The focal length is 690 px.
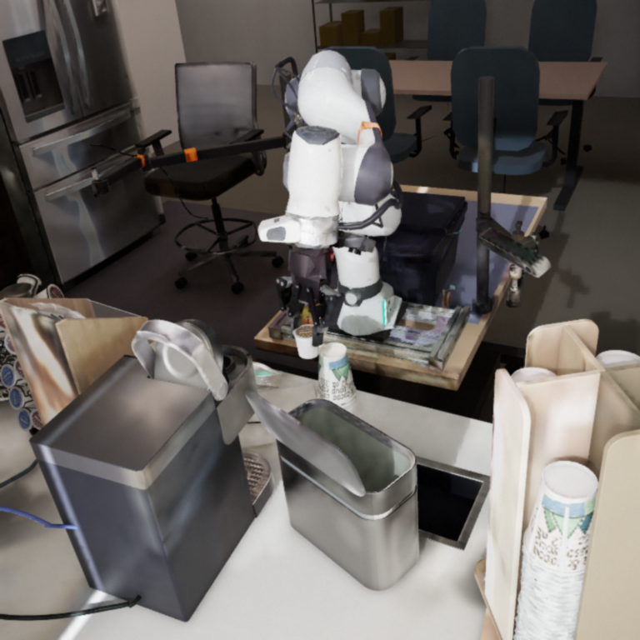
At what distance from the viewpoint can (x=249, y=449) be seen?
4.644ft

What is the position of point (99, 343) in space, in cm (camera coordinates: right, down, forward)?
(-38.2, 4.1, 119.1)

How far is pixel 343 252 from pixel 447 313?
37.7cm

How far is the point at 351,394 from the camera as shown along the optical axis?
150.7cm

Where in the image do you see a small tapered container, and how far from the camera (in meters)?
[301,337], 1.172 meters

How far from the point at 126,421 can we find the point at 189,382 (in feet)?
0.38

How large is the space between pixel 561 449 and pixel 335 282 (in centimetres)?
143.8

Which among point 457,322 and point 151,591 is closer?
point 151,591

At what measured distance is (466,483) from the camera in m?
1.30

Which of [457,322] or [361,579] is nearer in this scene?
[361,579]

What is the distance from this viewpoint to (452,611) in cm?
106.0

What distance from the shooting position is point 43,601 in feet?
3.74

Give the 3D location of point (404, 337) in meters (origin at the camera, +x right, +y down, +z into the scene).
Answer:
(0.230, 0.046, 1.870)

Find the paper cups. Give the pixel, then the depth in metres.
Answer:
[552, 591], 0.832 metres

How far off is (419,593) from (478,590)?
0.09 meters

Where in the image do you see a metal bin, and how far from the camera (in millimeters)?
(348,500), 1023 millimeters

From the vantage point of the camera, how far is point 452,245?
2.13m

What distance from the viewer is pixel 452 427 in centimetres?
142.1

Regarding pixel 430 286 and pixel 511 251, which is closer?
pixel 511 251

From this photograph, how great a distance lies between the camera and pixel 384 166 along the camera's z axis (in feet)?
3.72
